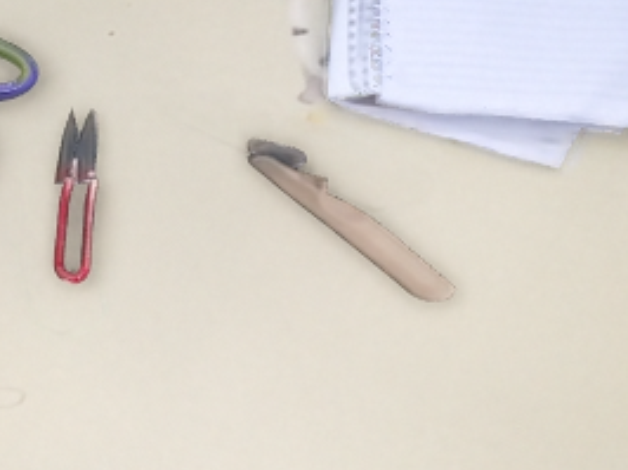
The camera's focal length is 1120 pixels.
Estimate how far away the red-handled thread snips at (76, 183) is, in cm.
69.2
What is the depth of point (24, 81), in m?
0.673
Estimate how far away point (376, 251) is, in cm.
69.6
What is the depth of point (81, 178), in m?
0.680
